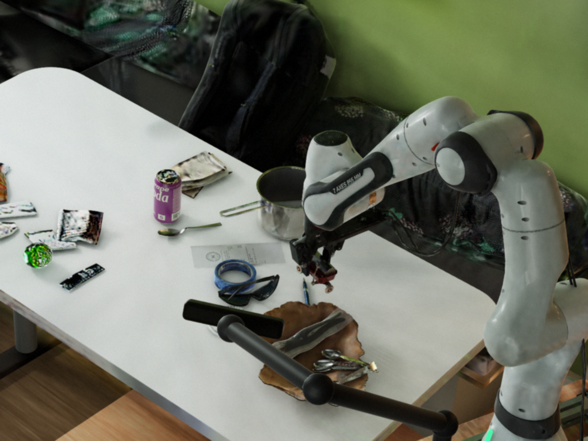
Q: How far is the clear wrapped packet at (341, 320) away from the purple soda can at (165, 206)? I need it in feet. Roughly is fine.
A: 2 feet
Q: Can you estimate how far the spot at (448, 91) is from the paper receipt at (245, 253)? I need it in feet. Roughly is fine.
A: My estimate is 3 feet.
Q: At what distance from the camera does the purple soda can at (165, 206) appear? I need it in feet. Roughly is fine.
A: The camera is 10 feet from the purple soda can at (165, 206).
Q: How far would I have to move to get from the spot at (21, 57) to the spot at (272, 234) in a straight line? I need it in feet. Roughly is fine.
A: Best guess: 5 feet.
Q: Is the spot at (574, 172) at less than 5 feet from the camera?
A: no
Q: Verify: the spot at (272, 234) has smaller depth from the camera than the spot at (68, 29).
A: yes
Q: What's the camera depth reading for the clear wrapped packet at (341, 320)? I need it in feet. Roughly is fine.
A: The camera is 10 feet from the clear wrapped packet at (341, 320).
